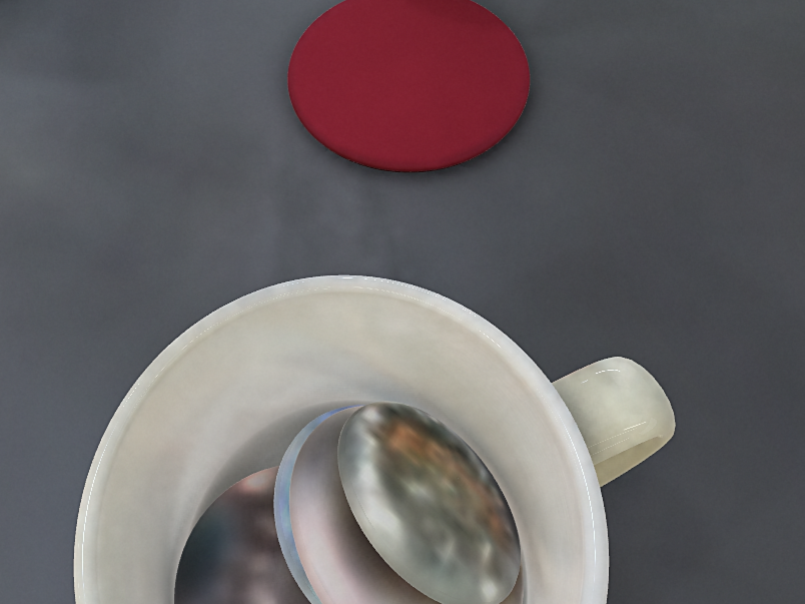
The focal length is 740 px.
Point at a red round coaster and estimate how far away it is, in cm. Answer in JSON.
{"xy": [348, 69], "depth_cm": 27.2}
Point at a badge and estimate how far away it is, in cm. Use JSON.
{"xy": [433, 524], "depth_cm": 15.0}
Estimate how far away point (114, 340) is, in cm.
22.4
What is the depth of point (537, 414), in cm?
12.3
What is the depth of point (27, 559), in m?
0.19
